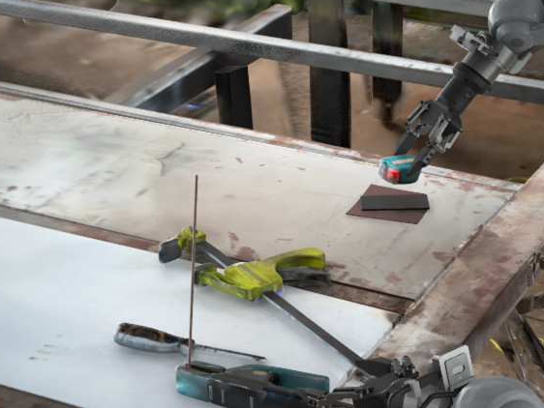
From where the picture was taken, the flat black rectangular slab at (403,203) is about 2.47 m away.
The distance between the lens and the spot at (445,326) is 2.13 m.
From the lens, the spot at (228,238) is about 2.40 m away.
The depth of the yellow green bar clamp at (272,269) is 2.23 m.
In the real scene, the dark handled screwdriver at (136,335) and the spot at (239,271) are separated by 0.22 m, point to point.
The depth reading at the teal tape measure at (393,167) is 2.48 m.
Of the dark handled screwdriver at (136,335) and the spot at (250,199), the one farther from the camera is the spot at (250,199).
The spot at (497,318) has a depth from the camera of 2.21 m.
